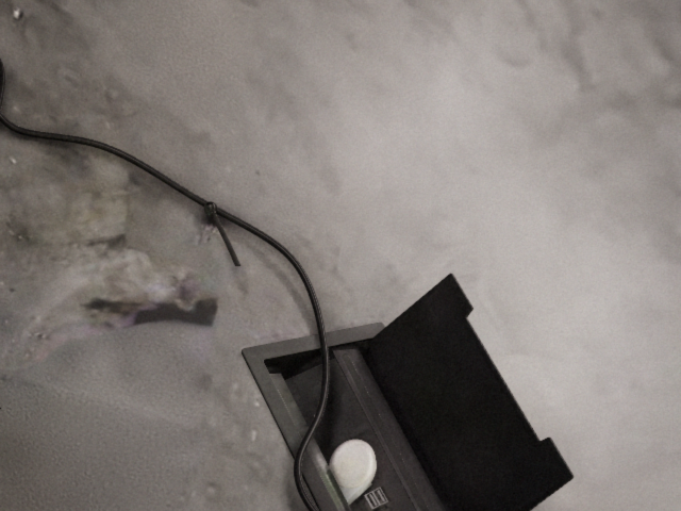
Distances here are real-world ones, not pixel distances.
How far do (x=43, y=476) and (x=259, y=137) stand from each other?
420 mm

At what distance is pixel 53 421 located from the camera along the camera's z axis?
1.199m

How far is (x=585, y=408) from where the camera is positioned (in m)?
1.391

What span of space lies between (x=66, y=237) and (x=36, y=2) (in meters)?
0.274

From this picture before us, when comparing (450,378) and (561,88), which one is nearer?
(450,378)

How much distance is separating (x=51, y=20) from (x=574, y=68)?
1.804 feet

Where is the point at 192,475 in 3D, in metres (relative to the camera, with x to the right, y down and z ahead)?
(-0.110, 0.163, 1.211)

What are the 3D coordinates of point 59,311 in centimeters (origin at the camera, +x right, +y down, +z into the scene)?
(-21.9, 4.3, 126.4)

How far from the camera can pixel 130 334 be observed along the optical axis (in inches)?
50.14

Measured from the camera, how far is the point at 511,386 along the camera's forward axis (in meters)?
1.377

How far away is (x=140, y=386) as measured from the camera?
1246mm

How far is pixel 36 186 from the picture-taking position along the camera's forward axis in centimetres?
133.6

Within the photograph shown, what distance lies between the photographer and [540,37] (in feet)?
5.584

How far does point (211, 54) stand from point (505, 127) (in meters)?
0.299

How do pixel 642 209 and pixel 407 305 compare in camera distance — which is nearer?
pixel 407 305

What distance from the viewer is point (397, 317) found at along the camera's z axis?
1.345 m

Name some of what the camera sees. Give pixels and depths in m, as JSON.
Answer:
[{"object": "black outlet lid", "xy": [487, 422], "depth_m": 1.280}, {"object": "black cable", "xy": [212, 209], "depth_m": 1.371}]

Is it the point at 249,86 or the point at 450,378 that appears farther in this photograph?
the point at 249,86
